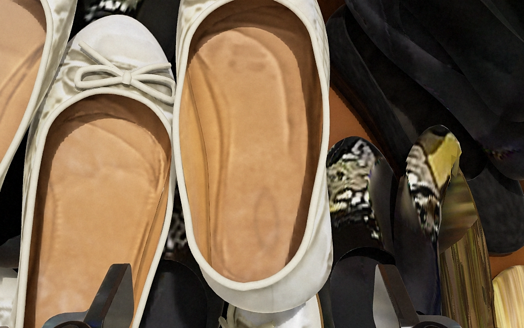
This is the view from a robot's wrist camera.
> Can you tell how far the spot at pixel (7, 64) is from the camera?
319 mm from the camera.
> Tell me which way, left or right, the TCP should go for the spot at pixel (298, 174).
Right, as far as I can tell.
> how far ahead of the gripper tips is the spot at pixel (282, 133) along its axis
Something like 121 mm.
